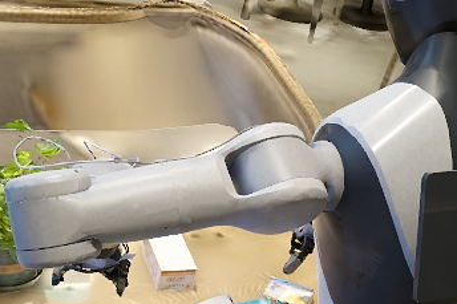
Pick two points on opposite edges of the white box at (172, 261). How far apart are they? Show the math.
Actual span ≈ 9.4 cm
Edge pixels: (148, 271), (191, 255)
Apparent span = √((191 − 148)² + (271 − 255)²) = 46 px
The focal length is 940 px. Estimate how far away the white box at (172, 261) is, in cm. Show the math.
Depth = focal length × actual span ÷ apparent span = 940 × 9.4 ÷ 46 = 192.1 cm
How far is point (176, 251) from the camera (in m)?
1.959
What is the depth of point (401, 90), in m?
1.269
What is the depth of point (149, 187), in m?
1.138
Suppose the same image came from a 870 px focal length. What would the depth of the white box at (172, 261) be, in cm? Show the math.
Depth = focal length × actual span ÷ apparent span = 870 × 9.4 ÷ 46 = 177.8 cm
